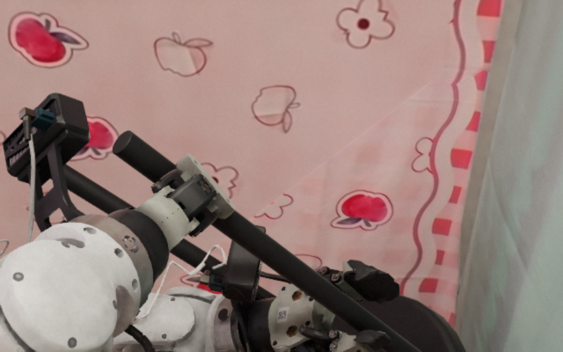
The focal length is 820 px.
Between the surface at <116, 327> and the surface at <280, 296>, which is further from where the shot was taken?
the surface at <280, 296>
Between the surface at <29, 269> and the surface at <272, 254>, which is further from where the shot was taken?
the surface at <272, 254>
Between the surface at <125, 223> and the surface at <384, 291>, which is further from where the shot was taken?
the surface at <384, 291>
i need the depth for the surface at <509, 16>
34.8 in
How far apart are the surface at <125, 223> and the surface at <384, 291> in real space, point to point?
13.2 in
